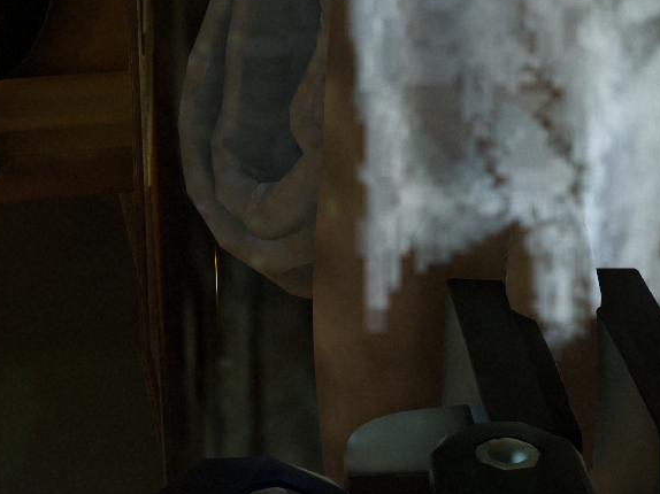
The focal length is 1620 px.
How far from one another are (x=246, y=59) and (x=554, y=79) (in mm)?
79

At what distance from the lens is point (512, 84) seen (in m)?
0.163

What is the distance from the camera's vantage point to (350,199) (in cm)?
16.0

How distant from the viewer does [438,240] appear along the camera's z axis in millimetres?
161

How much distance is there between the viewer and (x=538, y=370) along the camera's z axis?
0.143m

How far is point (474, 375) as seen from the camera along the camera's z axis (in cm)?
14.3

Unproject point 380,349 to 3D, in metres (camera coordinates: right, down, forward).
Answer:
(0.005, 0.010, 0.166)

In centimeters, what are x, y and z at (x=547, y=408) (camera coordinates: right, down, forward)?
(1.8, 1.3, 13.7)

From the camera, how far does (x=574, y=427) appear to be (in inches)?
5.26

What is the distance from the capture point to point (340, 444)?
0.563 feet

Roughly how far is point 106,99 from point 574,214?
42.7 centimetres

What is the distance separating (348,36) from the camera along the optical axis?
15.8cm

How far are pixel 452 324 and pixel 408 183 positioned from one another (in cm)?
1.4

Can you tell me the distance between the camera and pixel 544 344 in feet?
0.485

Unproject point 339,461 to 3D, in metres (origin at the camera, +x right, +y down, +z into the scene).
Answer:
(0.001, 0.023, 0.173)
